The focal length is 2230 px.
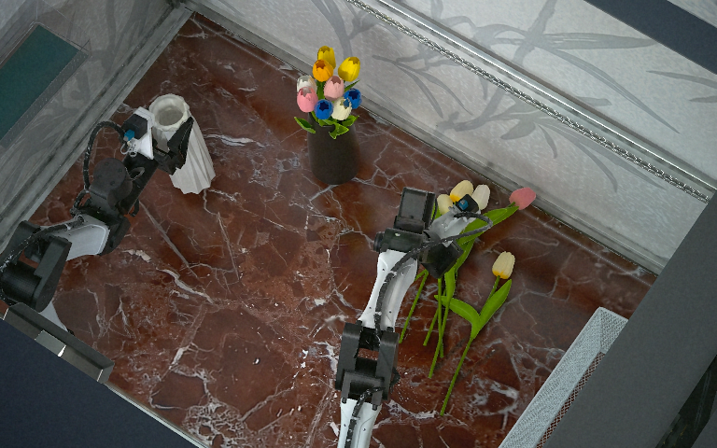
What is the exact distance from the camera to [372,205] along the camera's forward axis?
13.408 ft

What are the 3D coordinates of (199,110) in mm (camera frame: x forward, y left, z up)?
(4187, 299, 213)

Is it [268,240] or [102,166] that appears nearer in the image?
[102,166]

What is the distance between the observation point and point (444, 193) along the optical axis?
408.9cm

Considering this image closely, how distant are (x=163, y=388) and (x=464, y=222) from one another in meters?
0.609

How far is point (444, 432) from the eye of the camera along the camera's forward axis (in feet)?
12.792

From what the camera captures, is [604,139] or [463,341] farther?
[463,341]

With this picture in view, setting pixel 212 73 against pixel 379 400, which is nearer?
pixel 379 400

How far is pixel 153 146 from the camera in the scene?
3.863 meters

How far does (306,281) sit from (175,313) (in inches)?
9.60

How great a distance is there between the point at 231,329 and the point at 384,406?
312mm

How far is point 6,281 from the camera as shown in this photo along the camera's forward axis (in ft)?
11.823

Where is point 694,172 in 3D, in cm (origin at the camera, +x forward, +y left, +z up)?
(365.2, -54.9, 8.5)

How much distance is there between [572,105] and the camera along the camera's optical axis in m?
3.713

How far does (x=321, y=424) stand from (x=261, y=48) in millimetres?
777

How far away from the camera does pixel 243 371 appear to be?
396.6 cm

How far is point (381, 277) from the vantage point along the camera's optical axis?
3.702m
